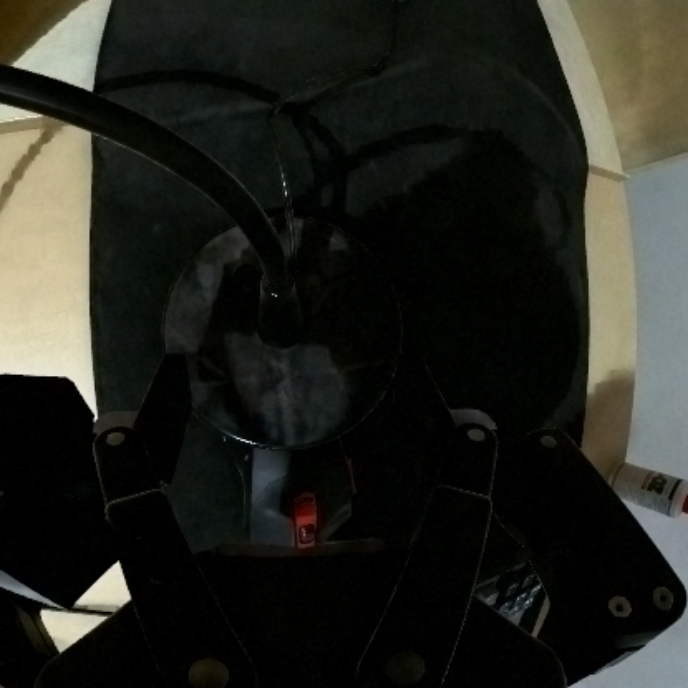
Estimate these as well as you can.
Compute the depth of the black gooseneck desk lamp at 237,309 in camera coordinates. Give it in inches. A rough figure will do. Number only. 7
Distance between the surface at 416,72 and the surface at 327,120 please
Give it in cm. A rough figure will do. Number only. 8
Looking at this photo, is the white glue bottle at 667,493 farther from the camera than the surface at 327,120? yes
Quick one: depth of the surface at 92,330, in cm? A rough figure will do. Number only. 19
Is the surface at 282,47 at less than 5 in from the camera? no
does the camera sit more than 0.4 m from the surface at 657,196 yes
